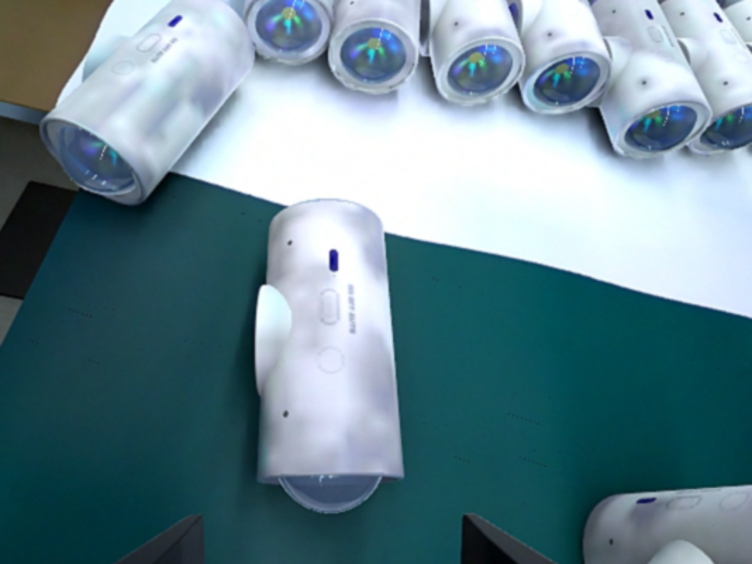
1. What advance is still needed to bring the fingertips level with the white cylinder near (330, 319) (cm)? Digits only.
5.7
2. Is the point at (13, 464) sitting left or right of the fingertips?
left
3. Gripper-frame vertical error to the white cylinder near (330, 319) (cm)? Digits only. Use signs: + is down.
-3.5
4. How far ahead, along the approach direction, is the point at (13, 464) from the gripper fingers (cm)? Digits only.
5.6
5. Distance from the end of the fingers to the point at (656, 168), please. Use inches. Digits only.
11.7
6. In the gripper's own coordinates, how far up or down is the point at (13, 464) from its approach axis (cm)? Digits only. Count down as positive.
1.5
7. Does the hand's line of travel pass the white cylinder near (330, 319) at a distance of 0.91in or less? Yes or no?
no
